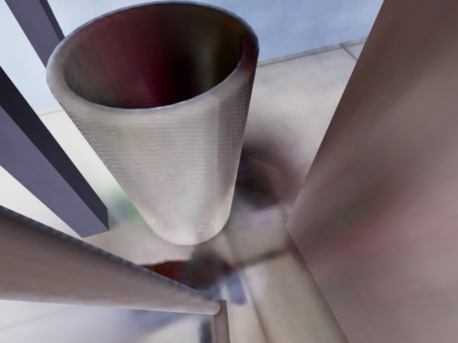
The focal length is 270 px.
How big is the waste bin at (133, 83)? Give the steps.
Actual size ≈ 19.4 cm
Edges: (114, 10), (236, 175)
Size in the image = √((236 - 114)² + (175 - 10)²) = 205 px
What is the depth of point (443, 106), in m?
0.14
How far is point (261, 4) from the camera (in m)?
0.51
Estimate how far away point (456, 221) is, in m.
0.15
